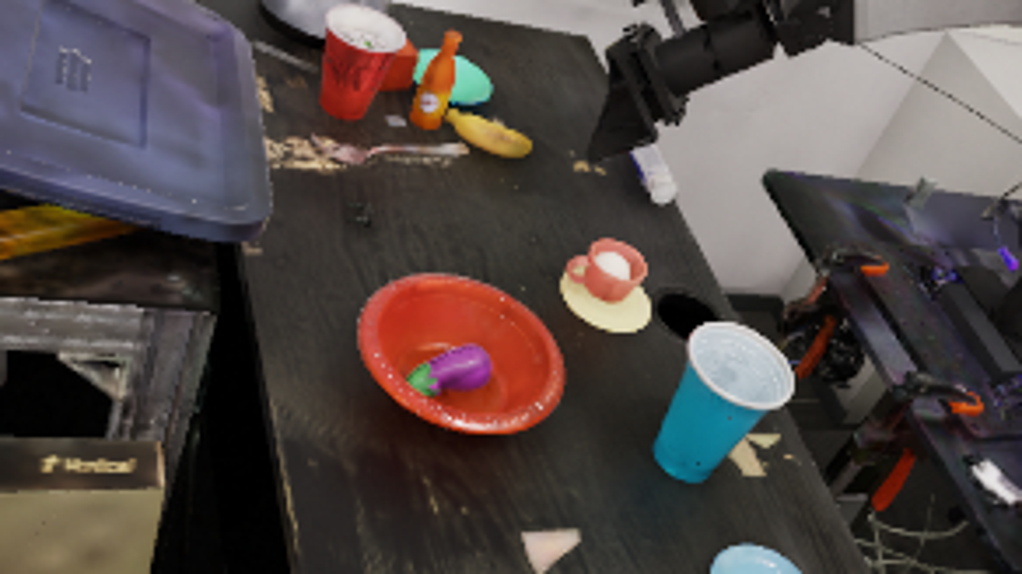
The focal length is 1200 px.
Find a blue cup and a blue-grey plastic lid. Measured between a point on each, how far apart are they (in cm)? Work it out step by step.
Blue cup: pixel (719, 358), depth ≈ 106.0 cm
Blue-grey plastic lid: pixel (152, 78), depth ≈ 98.4 cm
Offset in the image plane ≈ 52.1 cm
Depth offset = 106.0 - 98.4 = 7.6 cm
Straight-line distance = sqrt(offset in the image plane^2 + depth offset^2) = sqrt(52.1^2 + 7.6^2) = 52.7 cm
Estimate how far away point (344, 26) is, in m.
1.23
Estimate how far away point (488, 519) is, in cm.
94.1
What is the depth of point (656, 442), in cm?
106.7
